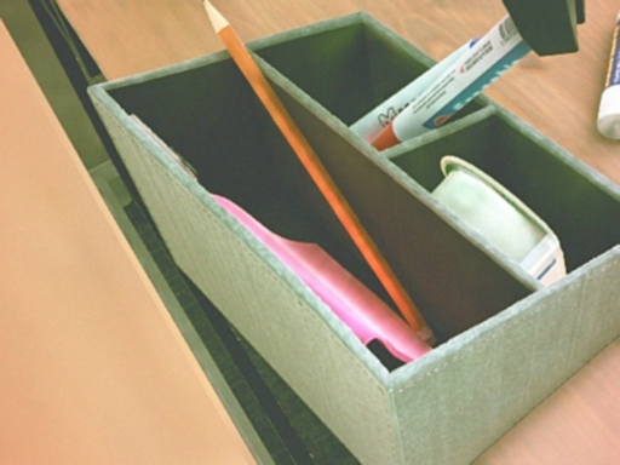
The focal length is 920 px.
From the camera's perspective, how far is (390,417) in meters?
0.29

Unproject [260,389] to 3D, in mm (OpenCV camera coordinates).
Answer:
(-59, 189, 1112)

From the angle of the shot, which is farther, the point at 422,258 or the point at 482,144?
the point at 482,144

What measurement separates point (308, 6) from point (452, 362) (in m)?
0.33

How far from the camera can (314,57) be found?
0.44m

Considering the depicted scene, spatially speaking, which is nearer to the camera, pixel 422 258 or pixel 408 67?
pixel 422 258

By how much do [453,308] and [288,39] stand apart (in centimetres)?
14.2

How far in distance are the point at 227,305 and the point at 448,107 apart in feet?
0.44

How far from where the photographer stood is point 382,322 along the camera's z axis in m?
0.39

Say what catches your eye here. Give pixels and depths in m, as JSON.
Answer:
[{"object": "marker", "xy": [451, 87], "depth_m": 0.376}, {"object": "orange pencil", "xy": [290, 131], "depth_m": 0.400}]

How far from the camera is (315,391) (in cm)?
37.8

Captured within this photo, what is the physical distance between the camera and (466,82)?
37.0 centimetres

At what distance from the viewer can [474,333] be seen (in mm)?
294

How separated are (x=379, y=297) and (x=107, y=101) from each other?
0.16 m

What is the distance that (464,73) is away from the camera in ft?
1.21

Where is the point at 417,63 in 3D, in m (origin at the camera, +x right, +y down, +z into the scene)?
(0.050, -0.079, 0.429)

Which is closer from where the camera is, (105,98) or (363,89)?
(105,98)

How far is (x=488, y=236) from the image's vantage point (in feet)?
1.12
